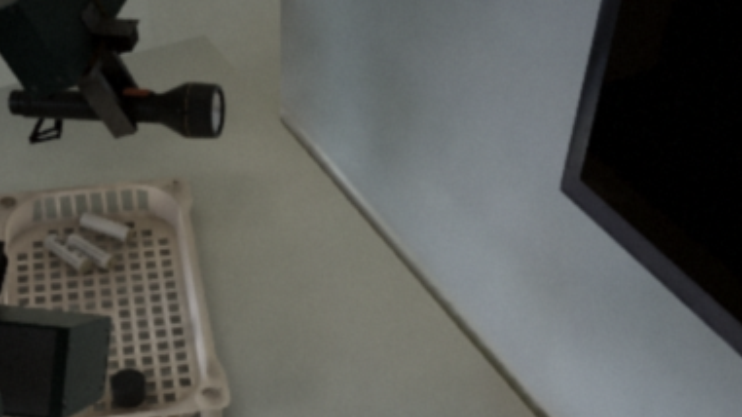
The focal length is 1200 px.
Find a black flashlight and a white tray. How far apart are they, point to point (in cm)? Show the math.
Black flashlight: pixel (176, 112), depth ≈ 105.3 cm
White tray: pixel (8, 211), depth ≈ 106.9 cm
Gap across the image ≈ 17.5 cm
Depth gap = 106.9 − 105.3 = 1.6 cm
Straight-line distance = √(gap across the image² + depth gap²) = √(17.5² + 1.6²) = 17.6 cm
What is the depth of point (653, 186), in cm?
60.5
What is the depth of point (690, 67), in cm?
55.6
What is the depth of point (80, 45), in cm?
100.9
